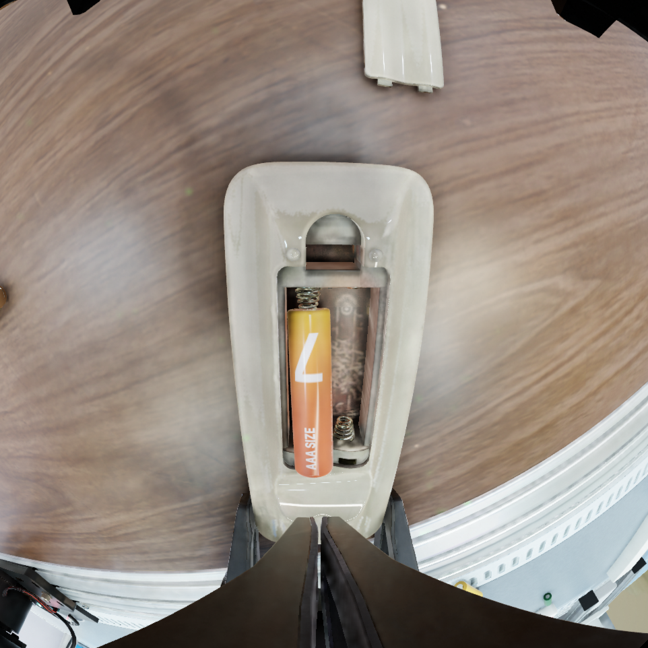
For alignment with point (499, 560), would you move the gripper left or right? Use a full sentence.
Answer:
The side of the gripper that point (499, 560) is on is the right.
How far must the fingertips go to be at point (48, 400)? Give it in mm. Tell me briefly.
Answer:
Right now, point (48, 400) is 119 mm from the gripper tips.
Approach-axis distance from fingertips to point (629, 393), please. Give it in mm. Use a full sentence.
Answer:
Looking down the gripper's axis, the fingertips are behind point (629, 393) by 42 mm.
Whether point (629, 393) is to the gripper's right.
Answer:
yes
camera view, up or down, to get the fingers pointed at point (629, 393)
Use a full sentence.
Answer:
Aiming the end effector at point (629, 393) requires, in the camera image, a move up.
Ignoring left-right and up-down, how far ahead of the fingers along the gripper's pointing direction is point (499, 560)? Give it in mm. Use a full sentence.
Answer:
Counting only the direction the gripper points, point (499, 560) is ahead of the jaw tips by 78 mm.
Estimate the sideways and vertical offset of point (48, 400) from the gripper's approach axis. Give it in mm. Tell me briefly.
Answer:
The gripper should go 111 mm left and 21 mm up.
